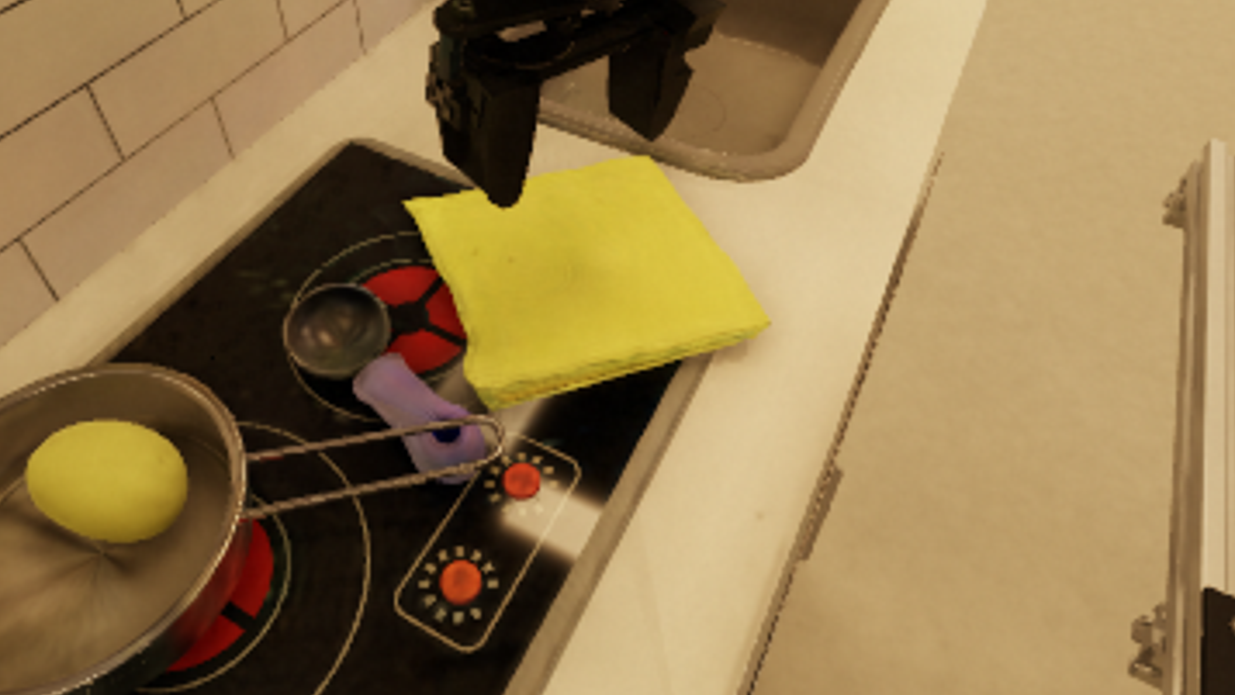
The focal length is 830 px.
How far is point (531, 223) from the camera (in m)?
0.334
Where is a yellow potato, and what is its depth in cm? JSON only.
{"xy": [136, 475], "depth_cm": 23.3}
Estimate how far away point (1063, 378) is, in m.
1.097
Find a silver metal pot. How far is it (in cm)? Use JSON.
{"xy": [29, 592], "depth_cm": 24.1}
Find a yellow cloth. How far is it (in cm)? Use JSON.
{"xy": [541, 264], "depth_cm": 32.0}
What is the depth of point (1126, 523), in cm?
95.8
